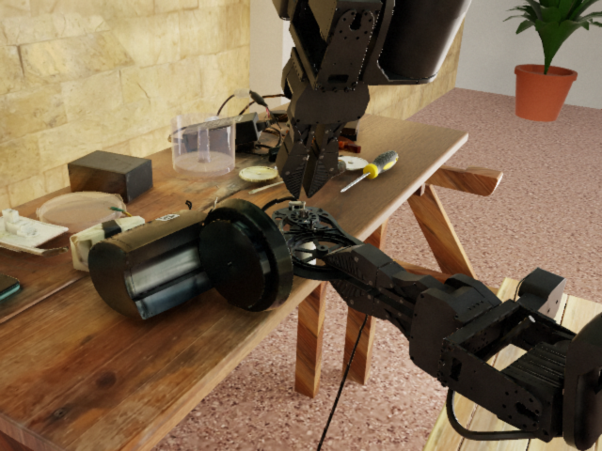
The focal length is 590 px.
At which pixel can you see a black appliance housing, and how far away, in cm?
[134, 285], 61.8 cm

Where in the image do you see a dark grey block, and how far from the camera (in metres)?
(118, 171), 0.892 metres

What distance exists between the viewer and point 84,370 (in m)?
0.563

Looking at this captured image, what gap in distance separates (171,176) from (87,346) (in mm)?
469

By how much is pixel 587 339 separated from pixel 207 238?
1.276 feet

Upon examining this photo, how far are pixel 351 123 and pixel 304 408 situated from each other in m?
0.804

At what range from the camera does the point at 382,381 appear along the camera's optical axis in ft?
5.544

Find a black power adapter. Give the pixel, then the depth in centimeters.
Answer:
[243, 126], 109.1 centimeters

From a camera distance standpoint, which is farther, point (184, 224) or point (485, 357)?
point (184, 224)

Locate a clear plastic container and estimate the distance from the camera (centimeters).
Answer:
(209, 149), 99.5 centimeters

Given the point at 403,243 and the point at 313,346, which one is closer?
the point at 313,346

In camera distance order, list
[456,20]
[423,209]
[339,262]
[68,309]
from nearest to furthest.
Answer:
[456,20]
[339,262]
[68,309]
[423,209]

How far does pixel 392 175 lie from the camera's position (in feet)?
3.492

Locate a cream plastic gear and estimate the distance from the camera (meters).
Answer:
(259, 174), 1.008 meters

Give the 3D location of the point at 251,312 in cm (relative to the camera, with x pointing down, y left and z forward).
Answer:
(9.8, 5.6, 66.1)

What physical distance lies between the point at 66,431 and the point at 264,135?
840mm

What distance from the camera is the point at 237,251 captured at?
1.993 ft

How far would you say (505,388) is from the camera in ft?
1.413

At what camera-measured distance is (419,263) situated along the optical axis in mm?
2314

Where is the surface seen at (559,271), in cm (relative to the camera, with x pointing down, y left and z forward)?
(17.9, -101.5, 230.7)

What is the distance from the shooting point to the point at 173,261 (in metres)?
0.651

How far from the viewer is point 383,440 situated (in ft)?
4.889
